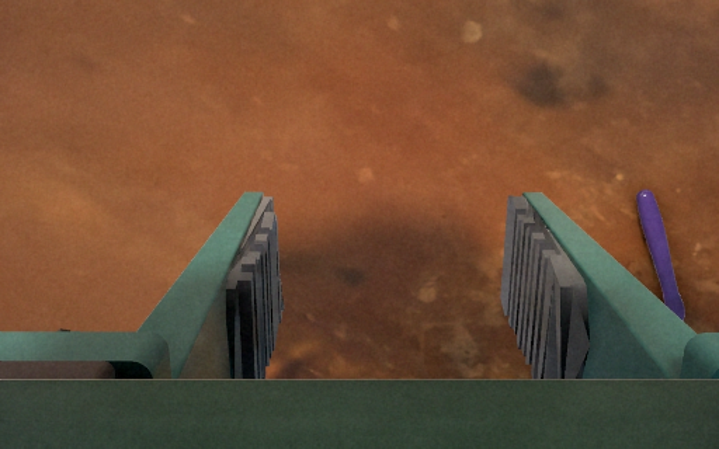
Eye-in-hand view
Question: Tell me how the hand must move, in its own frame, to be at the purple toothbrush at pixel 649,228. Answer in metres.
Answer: right: 0.172, then down: 0.089, then forward: 0.275

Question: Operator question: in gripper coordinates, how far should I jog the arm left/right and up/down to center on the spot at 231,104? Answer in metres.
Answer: left: 0.084, then down: 0.015

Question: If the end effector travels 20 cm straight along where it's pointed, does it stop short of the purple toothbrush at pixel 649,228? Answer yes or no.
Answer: Yes

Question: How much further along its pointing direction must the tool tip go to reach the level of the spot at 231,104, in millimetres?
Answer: 286

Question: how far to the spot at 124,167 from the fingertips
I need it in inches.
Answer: 13.0

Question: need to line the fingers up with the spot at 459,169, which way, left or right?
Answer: right

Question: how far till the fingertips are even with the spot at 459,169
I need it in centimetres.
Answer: 28.5

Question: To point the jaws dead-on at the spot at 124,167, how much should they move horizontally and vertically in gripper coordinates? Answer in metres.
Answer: left: 0.152, then down: 0.054

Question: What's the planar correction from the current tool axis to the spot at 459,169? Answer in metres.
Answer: right: 0.055, then down: 0.055

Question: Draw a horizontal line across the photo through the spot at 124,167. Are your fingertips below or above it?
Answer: Below

